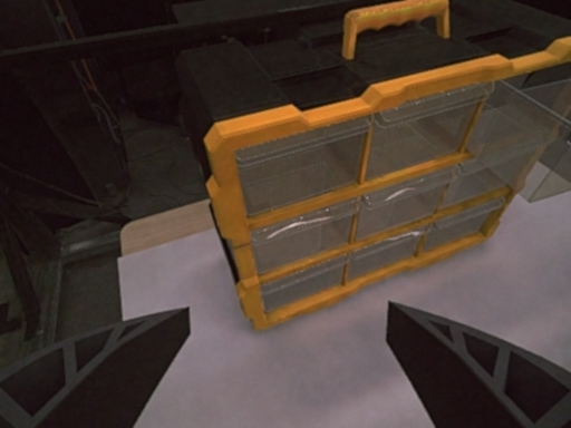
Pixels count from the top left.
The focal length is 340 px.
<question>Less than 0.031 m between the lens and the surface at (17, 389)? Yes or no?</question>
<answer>No.</answer>
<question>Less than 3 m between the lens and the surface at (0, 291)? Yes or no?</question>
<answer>Yes.</answer>
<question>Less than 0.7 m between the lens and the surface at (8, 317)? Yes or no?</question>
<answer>No.</answer>
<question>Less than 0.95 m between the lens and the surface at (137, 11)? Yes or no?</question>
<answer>No.</answer>
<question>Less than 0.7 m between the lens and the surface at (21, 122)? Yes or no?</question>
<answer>No.</answer>
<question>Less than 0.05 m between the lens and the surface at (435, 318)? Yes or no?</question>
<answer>No.</answer>
